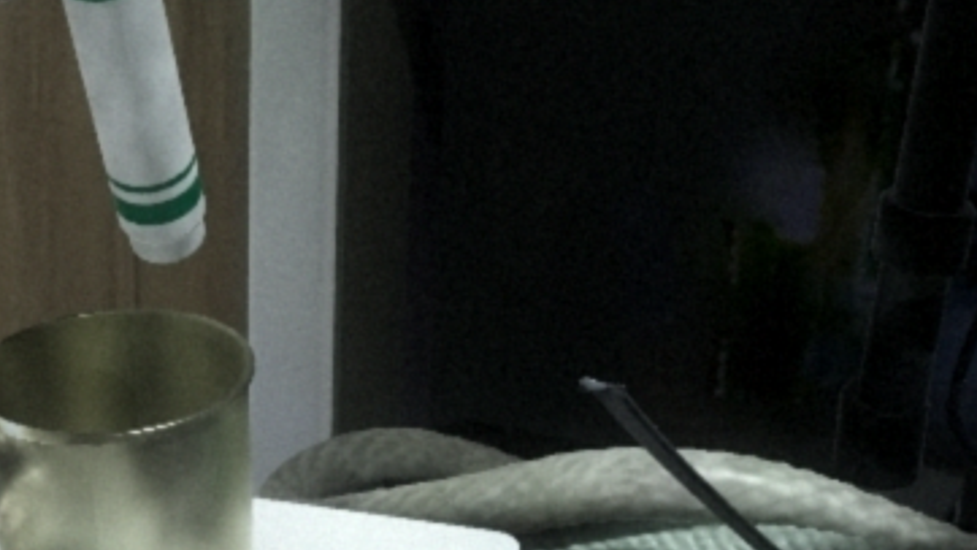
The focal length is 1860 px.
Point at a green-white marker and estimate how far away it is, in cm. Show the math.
Position in the image: (133, 55)
Opposite edges: (97, 130), (186, 110)
Span in the image = √((186 − 97)² + (130 − 110)²) = 91 px
Real span ≈ 1.8 cm
Depth = focal length × real span ÷ span in the image = 1860 × 1.8 ÷ 91 = 36.8 cm
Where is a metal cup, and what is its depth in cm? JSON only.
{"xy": [128, 407], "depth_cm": 43.6}
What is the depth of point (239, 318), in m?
1.23
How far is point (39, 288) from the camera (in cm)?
100.9
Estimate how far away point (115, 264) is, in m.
1.08
